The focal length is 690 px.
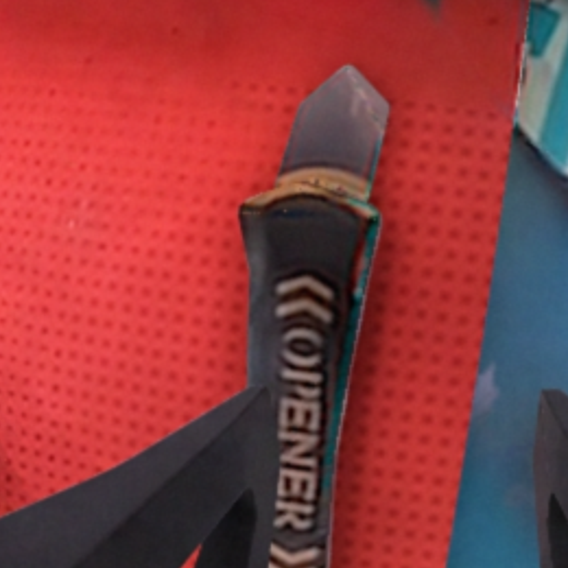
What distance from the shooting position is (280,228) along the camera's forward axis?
12.5cm

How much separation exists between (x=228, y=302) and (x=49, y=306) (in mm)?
42

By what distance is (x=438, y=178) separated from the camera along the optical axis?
0.421ft

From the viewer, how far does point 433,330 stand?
0.422ft

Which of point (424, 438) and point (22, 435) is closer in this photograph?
point (424, 438)

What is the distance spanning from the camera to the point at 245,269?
137 millimetres

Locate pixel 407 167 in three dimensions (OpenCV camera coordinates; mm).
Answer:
(23, -22, 130)

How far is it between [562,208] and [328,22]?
0.196ft

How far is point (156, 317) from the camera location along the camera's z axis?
14.2 cm

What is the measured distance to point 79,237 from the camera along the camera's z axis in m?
0.146

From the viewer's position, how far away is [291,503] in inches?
4.93

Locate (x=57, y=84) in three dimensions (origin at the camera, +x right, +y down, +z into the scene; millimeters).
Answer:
(-52, -44, 148)

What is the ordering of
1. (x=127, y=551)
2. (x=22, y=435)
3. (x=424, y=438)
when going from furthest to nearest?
(x=22, y=435) → (x=424, y=438) → (x=127, y=551)

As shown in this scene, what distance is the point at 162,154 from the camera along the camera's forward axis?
0.464 ft

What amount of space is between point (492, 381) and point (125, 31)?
107 millimetres

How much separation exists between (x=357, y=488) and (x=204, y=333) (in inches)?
1.69

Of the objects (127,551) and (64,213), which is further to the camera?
(64,213)

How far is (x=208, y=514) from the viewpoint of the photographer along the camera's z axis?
0.071 m

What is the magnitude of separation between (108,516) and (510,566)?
0.333 ft

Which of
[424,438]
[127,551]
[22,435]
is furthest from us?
[22,435]

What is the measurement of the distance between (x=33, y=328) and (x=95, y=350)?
0.016 metres

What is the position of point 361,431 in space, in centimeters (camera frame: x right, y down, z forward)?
(1.5, 2.9, 13.2)
